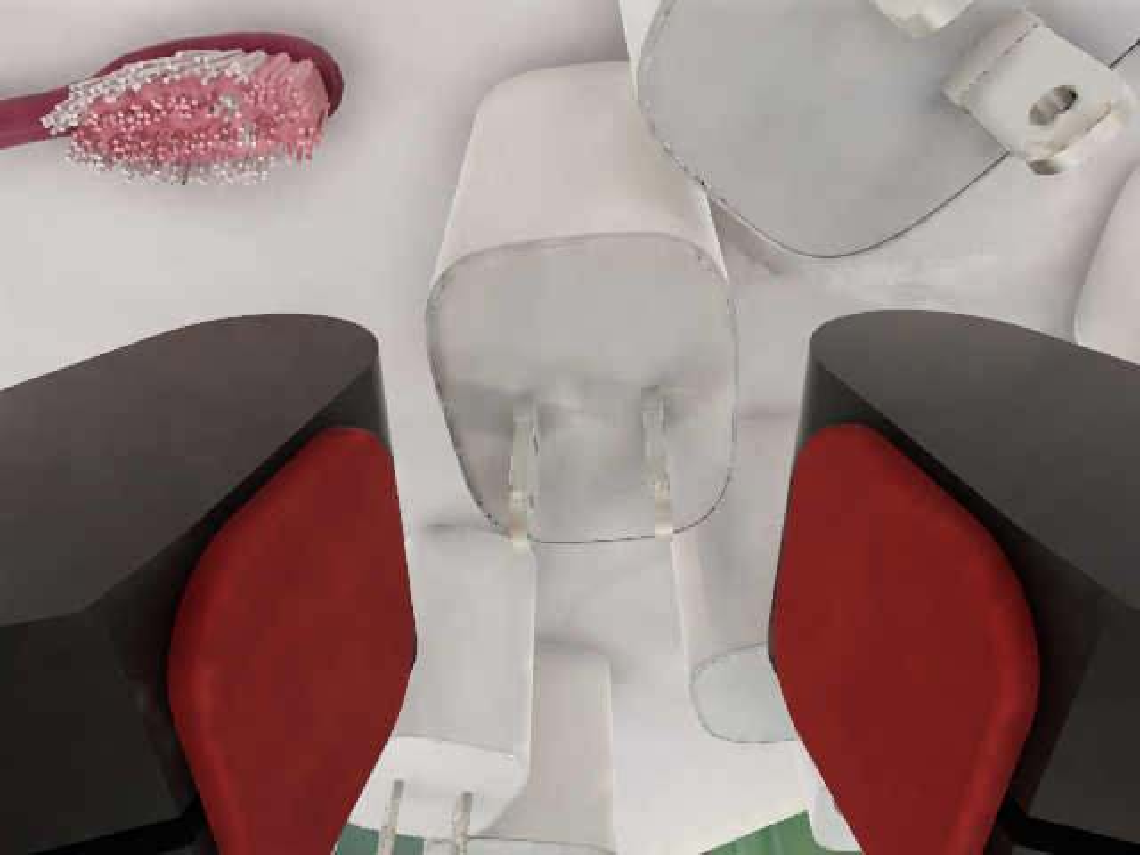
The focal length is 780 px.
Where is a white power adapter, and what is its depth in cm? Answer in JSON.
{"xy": [565, 207], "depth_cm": 7.1}
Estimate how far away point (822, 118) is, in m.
0.060
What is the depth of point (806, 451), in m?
0.070
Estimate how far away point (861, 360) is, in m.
0.072
